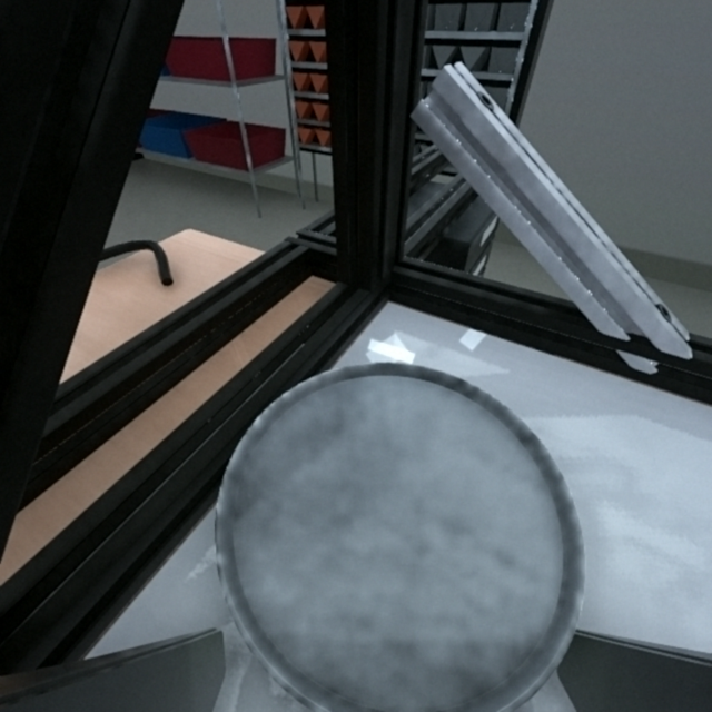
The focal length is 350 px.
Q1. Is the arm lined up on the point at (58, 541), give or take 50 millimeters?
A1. No

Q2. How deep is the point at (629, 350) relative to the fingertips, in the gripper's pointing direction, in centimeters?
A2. About 8 centimeters

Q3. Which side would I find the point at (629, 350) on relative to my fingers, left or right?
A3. Right

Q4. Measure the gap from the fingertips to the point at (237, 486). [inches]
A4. About 2 inches

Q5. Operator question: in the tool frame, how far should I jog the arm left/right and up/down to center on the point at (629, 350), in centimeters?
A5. 11 centimeters right / 5 centimeters up

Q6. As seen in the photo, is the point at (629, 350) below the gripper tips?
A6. No

